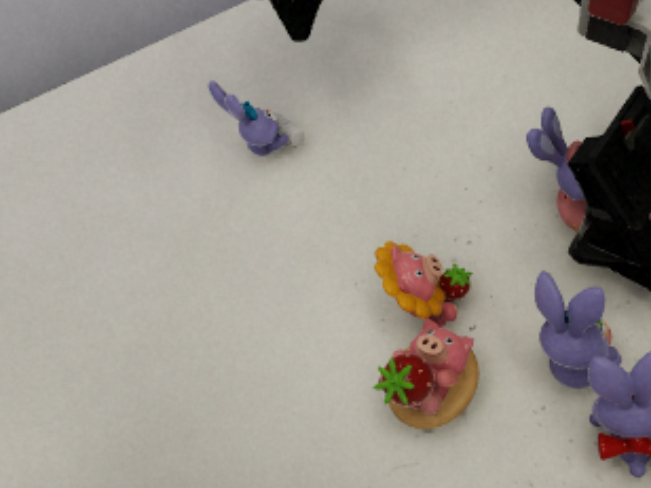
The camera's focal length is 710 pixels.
<question>Work out how far the purple rabbit toy at column 261, row 123 is from the camera's viewpoint. Use m.</question>
<answer>about 0.592 metres</answer>
<question>Can you see whether the surface at column 30, row 134 or the pink animal toy at column 402, row 277 is farther from the camera?</question>
<answer>the surface at column 30, row 134</answer>
<question>From the camera's point of view, which is nearer: the surface at column 400, row 161 or the surface at column 292, row 482?</question>
<answer>the surface at column 292, row 482</answer>
<question>Camera-to-surface at column 144, row 55 range? Use m.</question>
<answer>about 0.789 metres</answer>
<question>Report the depth value at the surface at column 413, row 91. Use m.</question>
<answer>about 0.618 metres</answer>
<question>Which sits closer to the camera, the surface at column 218, row 224 or the surface at column 559, row 229, in this frame?</question>
<answer>the surface at column 559, row 229</answer>
<question>Measure how far the surface at column 559, row 229 and the surface at column 218, row 224 are from each other. Use m.</question>
<answer>about 0.273 metres</answer>
